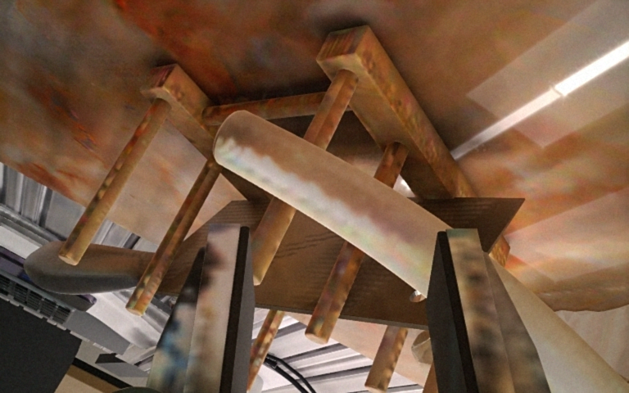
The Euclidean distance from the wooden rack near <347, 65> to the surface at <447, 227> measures 10.7 cm.
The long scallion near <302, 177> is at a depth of 18.1 cm.
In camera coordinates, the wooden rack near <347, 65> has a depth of 26.2 cm.
